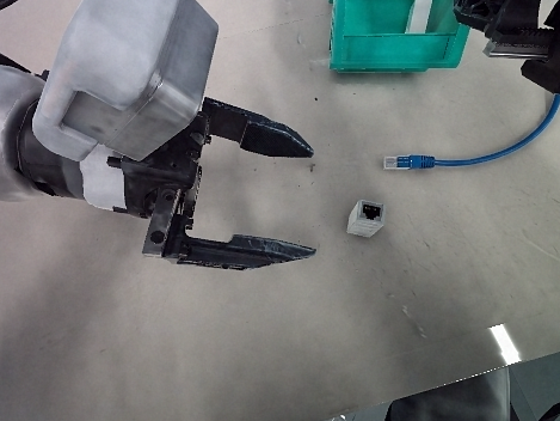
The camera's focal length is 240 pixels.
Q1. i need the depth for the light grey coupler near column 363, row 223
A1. 6.8 inches

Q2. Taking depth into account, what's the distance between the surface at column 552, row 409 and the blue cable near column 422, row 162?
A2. 7.9 inches

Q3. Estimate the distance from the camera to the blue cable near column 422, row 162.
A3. 8.3 inches

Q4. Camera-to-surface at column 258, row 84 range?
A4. 10.6 inches

